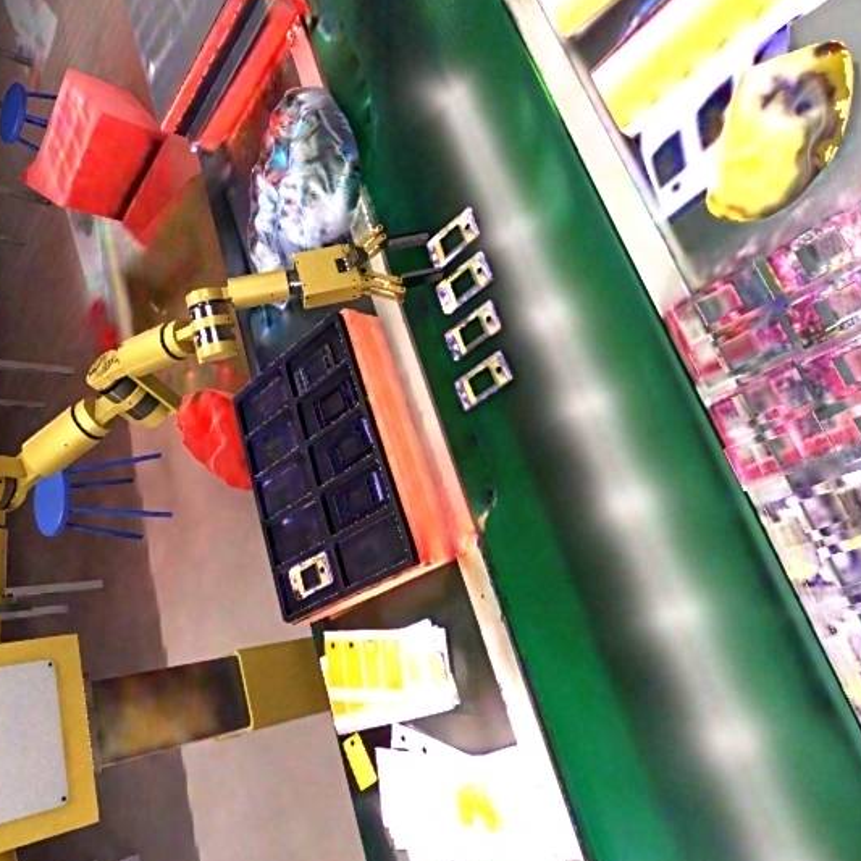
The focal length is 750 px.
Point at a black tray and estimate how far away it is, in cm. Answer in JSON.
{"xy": [289, 459], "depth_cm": 134.7}
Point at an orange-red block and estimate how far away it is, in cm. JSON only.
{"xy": [403, 435], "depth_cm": 122.6}
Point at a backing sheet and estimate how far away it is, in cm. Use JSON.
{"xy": [412, 648], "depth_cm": 121.0}
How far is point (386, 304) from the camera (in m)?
1.320
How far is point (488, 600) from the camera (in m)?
1.113
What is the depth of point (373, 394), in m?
1.220
